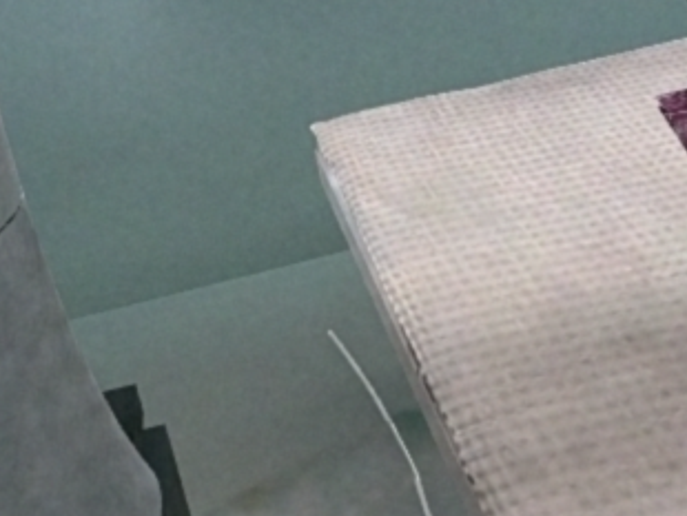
The depth of the point at 56,512 is 47.7 centimetres.
The distance between the camera and the point at 74,514 comes out to 48.3 centimetres.
Measured from the camera, the point at 532,246 is 67.3 centimetres away.
Along the optical axis, the point at 331,468 is offset behind the point at 550,382 by 109.4 centimetres.
